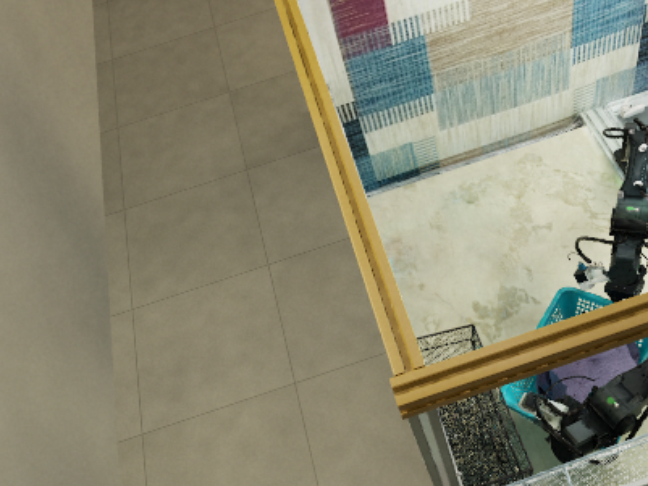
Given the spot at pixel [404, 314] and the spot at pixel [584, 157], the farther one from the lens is the spot at pixel [584, 157].
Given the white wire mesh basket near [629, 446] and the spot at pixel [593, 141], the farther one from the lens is the spot at pixel [593, 141].
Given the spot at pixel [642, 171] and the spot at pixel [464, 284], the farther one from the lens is the spot at pixel [464, 284].
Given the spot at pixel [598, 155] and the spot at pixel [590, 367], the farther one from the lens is the spot at pixel [598, 155].
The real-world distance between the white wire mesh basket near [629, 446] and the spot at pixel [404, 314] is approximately 0.70 meters.
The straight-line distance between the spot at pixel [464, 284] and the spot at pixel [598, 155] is 0.57 meters.
